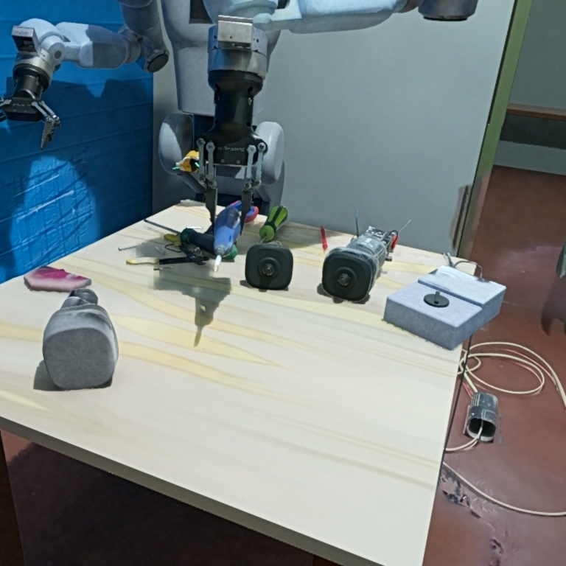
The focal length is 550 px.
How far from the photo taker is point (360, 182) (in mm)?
1677

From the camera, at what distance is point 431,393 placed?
0.618 metres

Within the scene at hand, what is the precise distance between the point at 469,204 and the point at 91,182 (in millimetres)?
1115

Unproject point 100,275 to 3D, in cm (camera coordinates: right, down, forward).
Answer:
(-27.3, -1.0, 82.4)

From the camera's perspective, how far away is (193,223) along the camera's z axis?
3.460ft

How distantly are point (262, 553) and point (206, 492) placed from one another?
0.608 m

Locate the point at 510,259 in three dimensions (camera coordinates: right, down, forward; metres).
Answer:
(0.983, -0.100, 2.382)

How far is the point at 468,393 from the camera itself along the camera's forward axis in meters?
1.475

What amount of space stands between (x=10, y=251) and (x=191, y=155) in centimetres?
67.1

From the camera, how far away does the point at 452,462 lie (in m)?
1.236

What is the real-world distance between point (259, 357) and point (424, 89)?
1.131m

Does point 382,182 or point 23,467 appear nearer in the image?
point 23,467

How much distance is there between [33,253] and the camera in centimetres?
151.0

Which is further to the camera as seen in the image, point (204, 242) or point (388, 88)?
point (388, 88)

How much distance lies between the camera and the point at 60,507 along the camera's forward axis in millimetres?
1049

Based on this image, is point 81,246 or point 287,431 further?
point 81,246

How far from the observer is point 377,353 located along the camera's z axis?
68.6 cm
